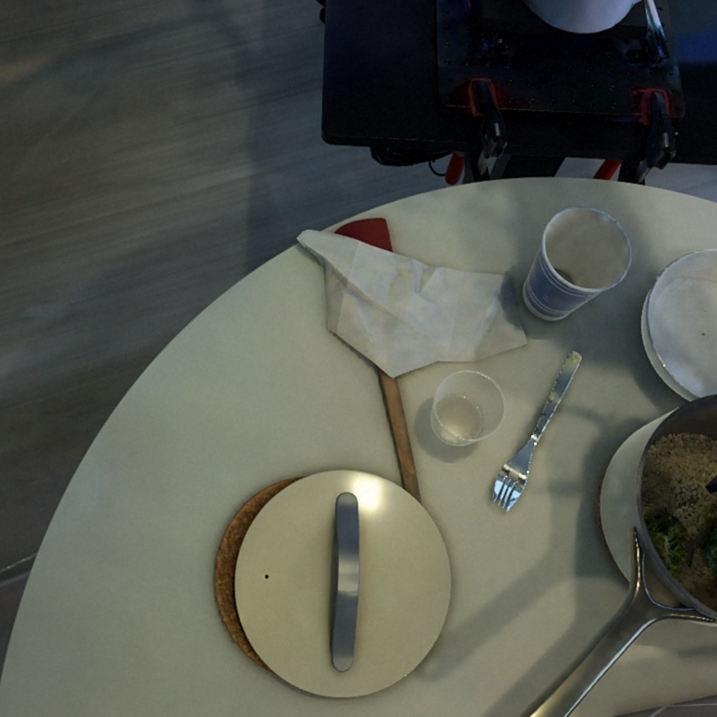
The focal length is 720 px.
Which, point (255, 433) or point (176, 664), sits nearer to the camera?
point (176, 664)

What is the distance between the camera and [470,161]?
90.6cm

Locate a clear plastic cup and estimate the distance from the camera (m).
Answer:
[476, 407], 0.753 m

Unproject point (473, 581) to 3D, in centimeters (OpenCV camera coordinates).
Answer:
(11.1, 21.5, 69.9)

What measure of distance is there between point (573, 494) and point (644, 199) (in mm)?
362

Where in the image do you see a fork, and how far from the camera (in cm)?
(514, 467), 73.4 cm

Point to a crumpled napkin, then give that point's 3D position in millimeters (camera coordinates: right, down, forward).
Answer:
(375,319), at (18, -41, 759)

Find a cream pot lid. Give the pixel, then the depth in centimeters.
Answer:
[337,542], 66.1 centimeters

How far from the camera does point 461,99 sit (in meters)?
0.87

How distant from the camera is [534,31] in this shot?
0.88 meters

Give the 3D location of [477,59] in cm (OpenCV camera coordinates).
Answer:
(14.7, -36.8, 89.2)

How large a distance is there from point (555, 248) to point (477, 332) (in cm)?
12.2

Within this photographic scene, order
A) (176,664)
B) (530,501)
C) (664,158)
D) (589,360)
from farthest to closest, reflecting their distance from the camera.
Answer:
1. (664,158)
2. (589,360)
3. (530,501)
4. (176,664)

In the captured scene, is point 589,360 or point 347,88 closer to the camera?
point 589,360

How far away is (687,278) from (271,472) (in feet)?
1.63

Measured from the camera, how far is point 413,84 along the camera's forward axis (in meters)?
0.89

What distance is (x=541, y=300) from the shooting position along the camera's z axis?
2.462 ft

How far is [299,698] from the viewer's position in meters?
0.66

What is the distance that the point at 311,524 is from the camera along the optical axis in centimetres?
68.7

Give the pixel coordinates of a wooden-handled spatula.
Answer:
[401,434]

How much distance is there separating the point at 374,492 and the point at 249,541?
12.7 centimetres

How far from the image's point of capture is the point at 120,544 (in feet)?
2.26
